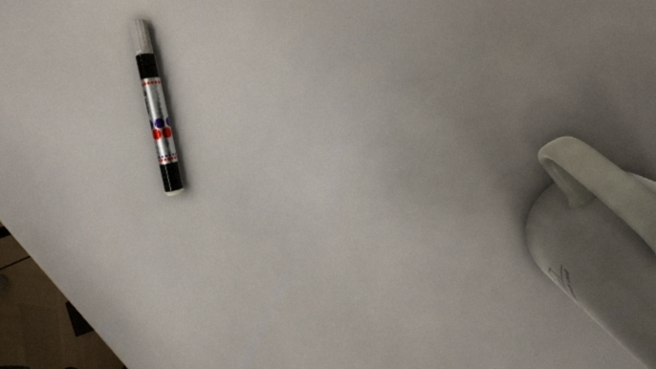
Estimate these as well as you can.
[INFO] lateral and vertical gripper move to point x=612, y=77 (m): 0.204 right, 0.040 up
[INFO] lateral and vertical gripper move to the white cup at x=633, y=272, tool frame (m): 0.149 right, 0.027 down
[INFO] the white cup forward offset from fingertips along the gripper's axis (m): 0.058
